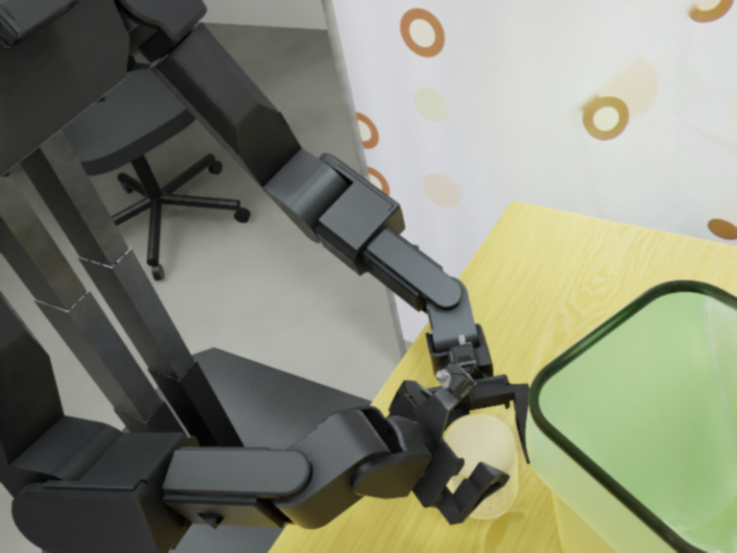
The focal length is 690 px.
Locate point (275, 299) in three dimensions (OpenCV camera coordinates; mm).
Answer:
(-296, 72, 2213)

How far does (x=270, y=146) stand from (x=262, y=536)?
0.811 metres

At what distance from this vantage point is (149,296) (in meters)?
1.127

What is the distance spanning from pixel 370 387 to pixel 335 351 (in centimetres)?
17.4

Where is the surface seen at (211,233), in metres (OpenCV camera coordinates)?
(-0.569, -0.155, 2.508)

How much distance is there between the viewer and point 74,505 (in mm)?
656

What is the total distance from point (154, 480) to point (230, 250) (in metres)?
1.816

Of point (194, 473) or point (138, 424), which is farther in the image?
point (138, 424)

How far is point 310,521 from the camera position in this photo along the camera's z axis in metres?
0.638

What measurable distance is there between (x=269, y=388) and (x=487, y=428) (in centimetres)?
93.9

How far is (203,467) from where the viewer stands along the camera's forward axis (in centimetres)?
65.2

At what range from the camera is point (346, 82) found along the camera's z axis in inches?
50.86

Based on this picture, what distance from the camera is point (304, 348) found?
80.48 inches

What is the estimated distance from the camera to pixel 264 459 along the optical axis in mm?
636

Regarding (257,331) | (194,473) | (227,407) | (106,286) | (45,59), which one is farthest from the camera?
(257,331)

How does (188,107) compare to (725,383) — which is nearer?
(725,383)

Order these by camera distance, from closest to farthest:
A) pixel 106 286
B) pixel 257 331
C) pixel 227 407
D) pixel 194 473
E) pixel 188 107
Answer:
pixel 194 473 < pixel 188 107 < pixel 106 286 < pixel 227 407 < pixel 257 331

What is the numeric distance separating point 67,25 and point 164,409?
693 mm

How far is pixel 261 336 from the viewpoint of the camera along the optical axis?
210.9cm

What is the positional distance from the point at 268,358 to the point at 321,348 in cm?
16.2

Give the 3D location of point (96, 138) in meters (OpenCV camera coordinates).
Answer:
(-0.851, -0.431, 2.164)

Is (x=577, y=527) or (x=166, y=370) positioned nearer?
(x=577, y=527)

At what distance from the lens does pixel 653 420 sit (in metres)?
0.704
